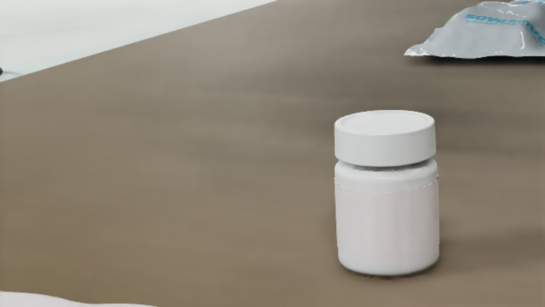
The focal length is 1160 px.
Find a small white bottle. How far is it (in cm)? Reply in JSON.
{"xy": [404, 231], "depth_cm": 36.9}
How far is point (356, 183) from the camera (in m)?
0.37
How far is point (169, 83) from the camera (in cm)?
70.7
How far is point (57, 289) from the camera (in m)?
0.38
